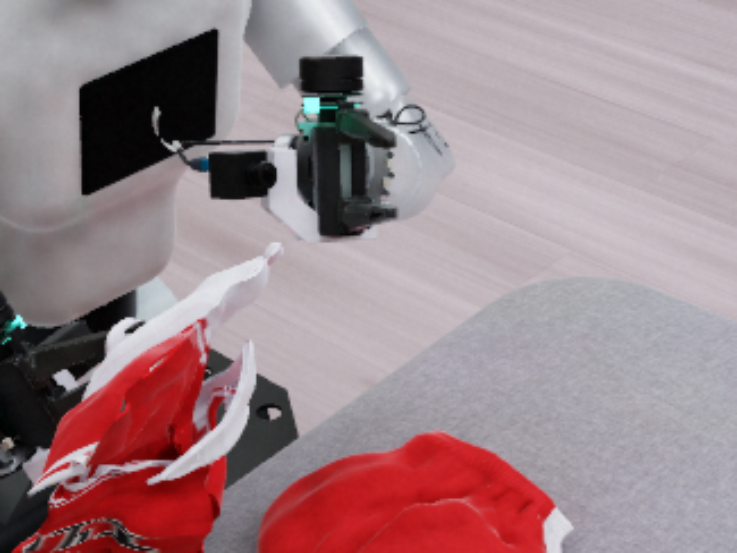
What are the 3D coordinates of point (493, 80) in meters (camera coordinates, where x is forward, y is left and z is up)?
(2.973, -0.190, 0.300)

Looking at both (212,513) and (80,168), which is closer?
(212,513)

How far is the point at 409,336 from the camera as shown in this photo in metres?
2.42

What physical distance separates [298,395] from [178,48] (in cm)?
96.4

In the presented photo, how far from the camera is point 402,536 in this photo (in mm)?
1444

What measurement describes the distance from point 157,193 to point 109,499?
16.72 inches

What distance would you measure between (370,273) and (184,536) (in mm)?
1356

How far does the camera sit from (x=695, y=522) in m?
1.54

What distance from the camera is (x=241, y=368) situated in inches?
47.90

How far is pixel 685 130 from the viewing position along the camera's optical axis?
2816 millimetres

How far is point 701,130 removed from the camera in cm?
281.4

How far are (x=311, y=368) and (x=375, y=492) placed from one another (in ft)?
2.92

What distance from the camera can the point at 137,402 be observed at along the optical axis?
1108 mm

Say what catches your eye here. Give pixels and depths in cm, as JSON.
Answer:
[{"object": "red jersey", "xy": [112, 486], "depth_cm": 116.3}]

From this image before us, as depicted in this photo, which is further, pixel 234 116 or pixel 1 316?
pixel 234 116

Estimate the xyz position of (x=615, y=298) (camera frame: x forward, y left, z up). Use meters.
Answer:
(1.849, -0.233, -0.020)

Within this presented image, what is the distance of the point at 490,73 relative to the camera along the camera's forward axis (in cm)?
299.2

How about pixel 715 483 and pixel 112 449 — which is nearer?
pixel 112 449
